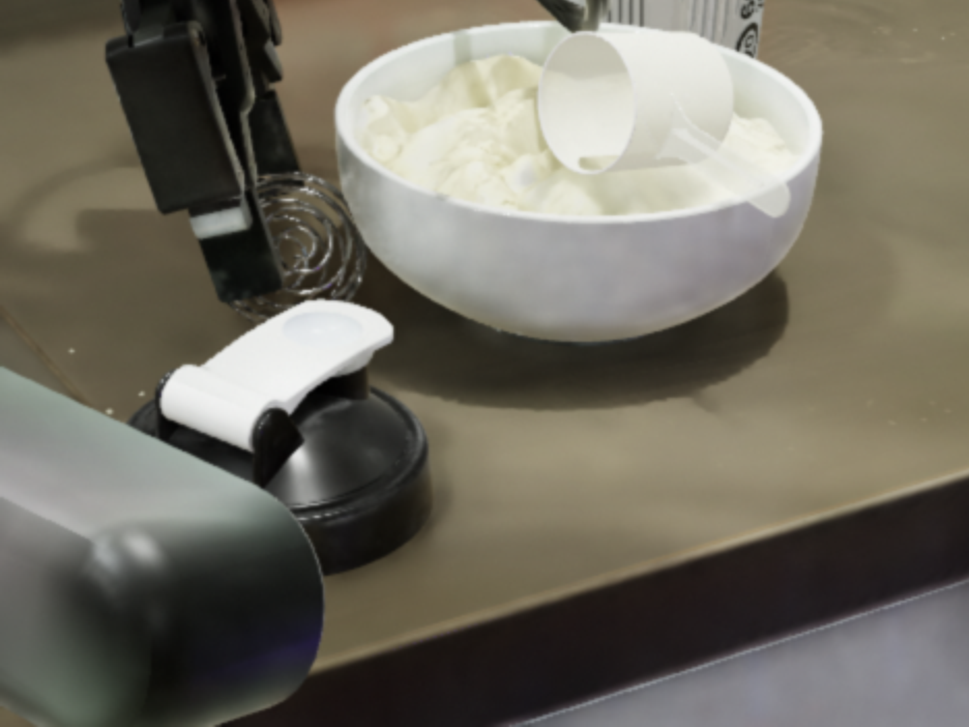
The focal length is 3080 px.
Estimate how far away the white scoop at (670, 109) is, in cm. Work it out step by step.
Physical size ≈ 4.6 cm
Edge pixels: (658, 167), (688, 33)
Size in the image = √((688 - 658)² + (167 - 33)²) = 137 px
Depth = focal length × physical size / size in the image = 3080 × 4.6 / 137 = 103.4 cm
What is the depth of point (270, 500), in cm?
39.8
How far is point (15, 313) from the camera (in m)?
1.042
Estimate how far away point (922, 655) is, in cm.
101.2
